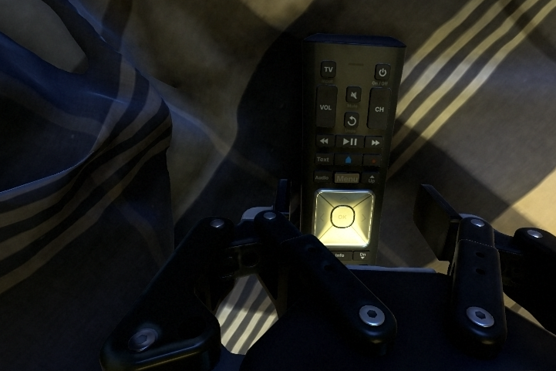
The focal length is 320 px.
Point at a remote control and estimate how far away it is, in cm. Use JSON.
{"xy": [344, 164], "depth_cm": 16.6}
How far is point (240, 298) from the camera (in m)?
0.195
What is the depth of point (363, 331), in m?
0.069
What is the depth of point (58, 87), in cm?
10.4
